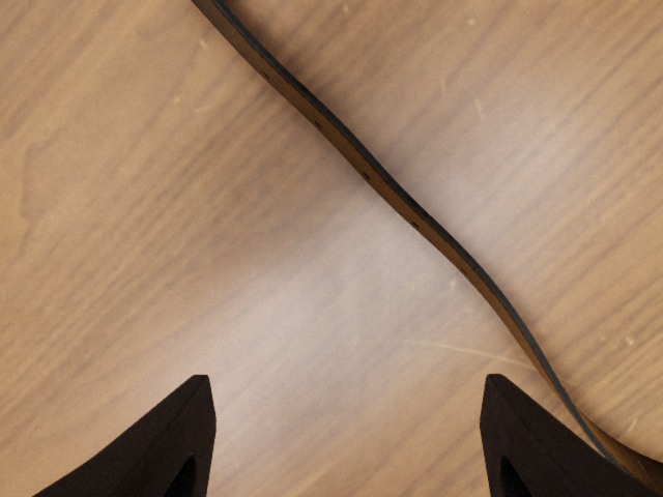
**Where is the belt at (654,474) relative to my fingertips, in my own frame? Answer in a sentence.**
Travel 121 millimetres right, 103 millimetres down and 67 millimetres forward.

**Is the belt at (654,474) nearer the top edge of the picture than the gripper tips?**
No.

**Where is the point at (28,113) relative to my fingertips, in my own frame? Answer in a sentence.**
Travel 120 millimetres left, 23 millimetres up and 121 millimetres forward.

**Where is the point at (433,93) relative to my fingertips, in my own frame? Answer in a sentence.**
Travel 31 millimetres right, 31 millimetres up and 123 millimetres forward.

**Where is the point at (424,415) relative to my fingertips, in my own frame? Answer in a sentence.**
Travel 33 millimetres right, 90 millimetres down and 83 millimetres forward.

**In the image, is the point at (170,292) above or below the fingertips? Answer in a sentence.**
In the image, the point at (170,292) is above the fingertips.

